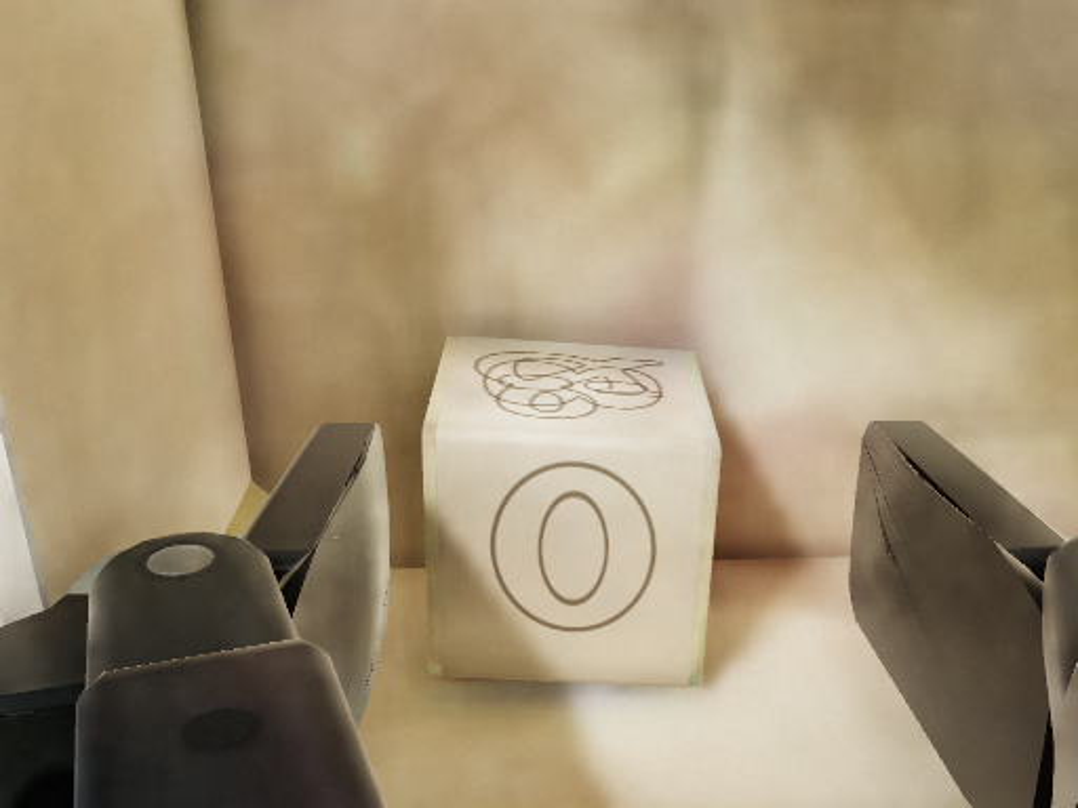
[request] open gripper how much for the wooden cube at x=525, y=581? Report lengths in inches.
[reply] 1.2 inches.
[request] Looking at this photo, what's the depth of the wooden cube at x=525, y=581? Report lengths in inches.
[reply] 4.8 inches.
